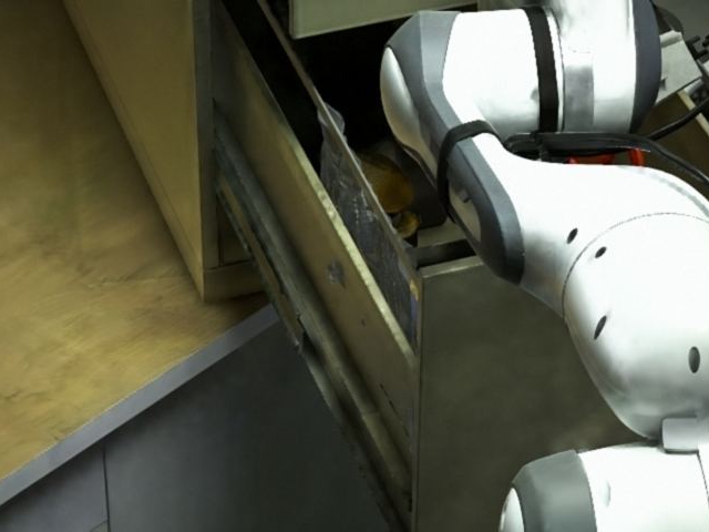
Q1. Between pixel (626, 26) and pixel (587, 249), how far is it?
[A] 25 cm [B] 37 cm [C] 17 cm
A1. A

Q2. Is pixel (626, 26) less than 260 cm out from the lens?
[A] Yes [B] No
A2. A

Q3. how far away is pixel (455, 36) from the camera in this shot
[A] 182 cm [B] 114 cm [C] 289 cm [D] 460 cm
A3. A

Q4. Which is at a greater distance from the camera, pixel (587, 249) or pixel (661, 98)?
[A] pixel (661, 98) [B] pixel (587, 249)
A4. A

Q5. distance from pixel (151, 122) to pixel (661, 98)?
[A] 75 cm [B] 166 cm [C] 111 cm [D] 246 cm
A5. A

